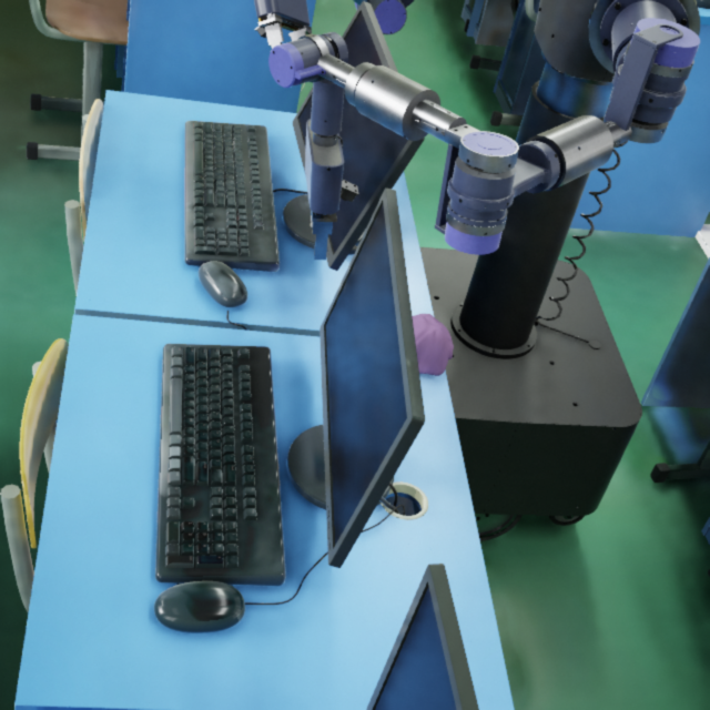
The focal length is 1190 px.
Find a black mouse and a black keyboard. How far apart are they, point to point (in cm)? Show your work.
Black mouse: at (224, 284), depth ≈ 196.1 cm
Black keyboard: at (242, 201), depth ≈ 216.3 cm
Gap across the image ≈ 16.3 cm
Depth gap = 216.3 - 196.1 = 20.2 cm
Total distance = sqrt(gap across the image^2 + depth gap^2) = sqrt(16.3^2 + 20.2^2) = 26.0 cm
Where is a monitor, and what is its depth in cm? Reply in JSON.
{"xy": [435, 656], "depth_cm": 114.9}
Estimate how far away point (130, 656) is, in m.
1.44
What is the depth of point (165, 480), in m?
1.63
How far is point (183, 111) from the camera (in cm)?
241.0
